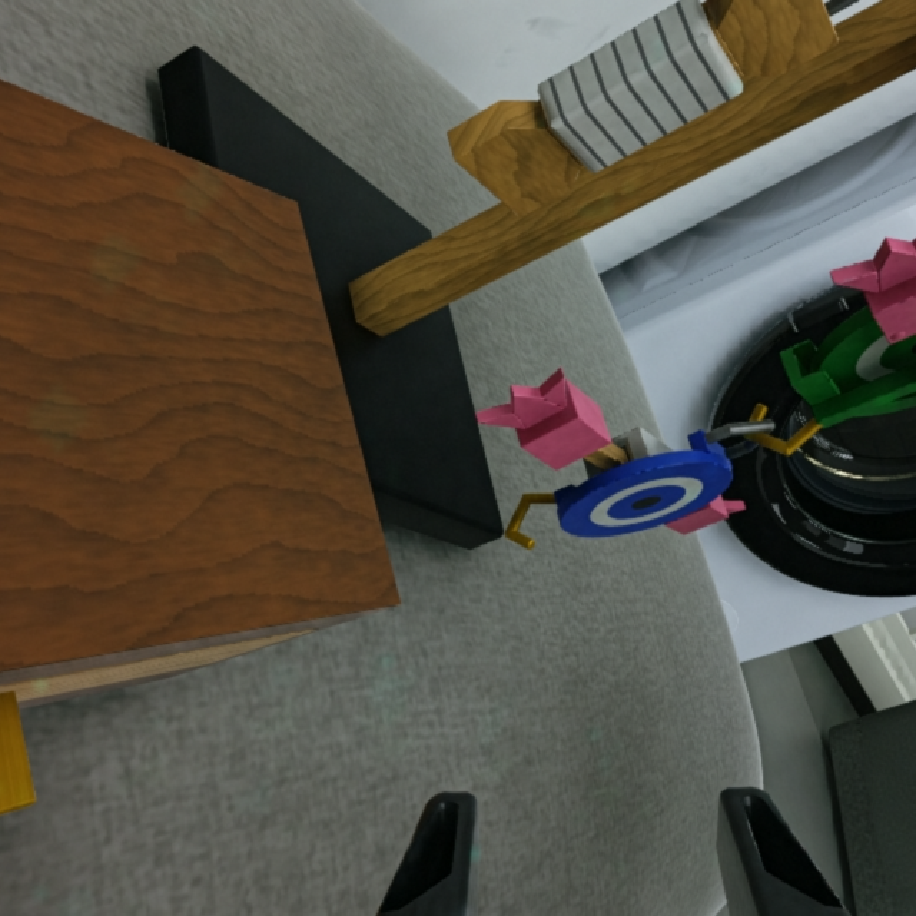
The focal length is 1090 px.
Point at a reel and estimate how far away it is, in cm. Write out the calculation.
Location: (683, 82)
Endpoints: (629, 30), (681, 125)
Size in pixels = √((681 − 629)² + (125 − 30)²) = 108 px
Physical size ≈ 2.4 cm
Distance = focal length × physical size / size in pixels = 1090 × 2.4 / 108 = 24.2 cm
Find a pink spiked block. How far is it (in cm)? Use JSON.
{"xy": [563, 415], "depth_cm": 23.5}
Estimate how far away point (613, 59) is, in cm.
22.5
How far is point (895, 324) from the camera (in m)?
0.204
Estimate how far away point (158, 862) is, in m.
0.220
